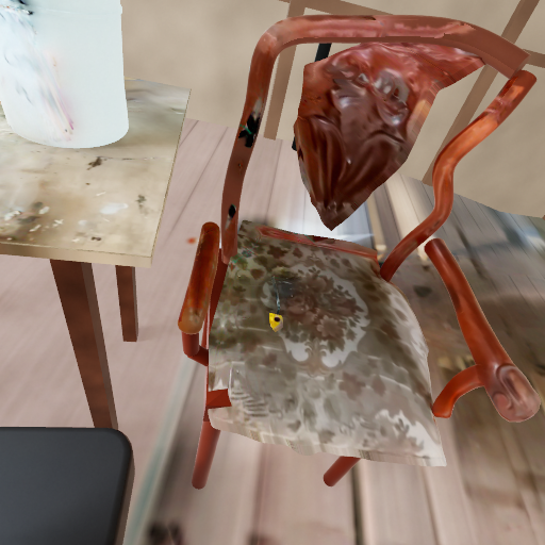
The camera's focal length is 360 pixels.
Operator: Estimate the distance between the camera and the spot at pixel (398, 249).
Options: 44.3 centimeters | 147.3 centimeters | 98.7 centimeters | 66.1 centimeters
Robot: 98.7 centimeters
Operator: Find the distance between the spot at pixel (85, 83) and the camera.
Options: 50.3 centimeters | 107.2 centimeters
Robot: 50.3 centimeters
Operator: How far away does the patterned upholstered chair seen at (354, 120) sit from the point where this was shot?
Options: 81.9 centimeters | 154.5 centimeters
Robot: 81.9 centimeters
Operator: Which has the larger depth value, the spot at pixel (3, 75) or the spot at pixel (476, 333)?
Options: the spot at pixel (476, 333) | the spot at pixel (3, 75)
Robot: the spot at pixel (476, 333)
Operator: Can you tell how far the spot at pixel (212, 385) is from the camera?
Options: 31.6 centimeters | 14.4 centimeters | 69.5 centimeters
Robot: 69.5 centimeters
Operator: Give the depth of the spot at pixel (103, 99) relative to the camera.
Options: 28.9 centimeters | 53.5 centimeters
Robot: 53.5 centimeters
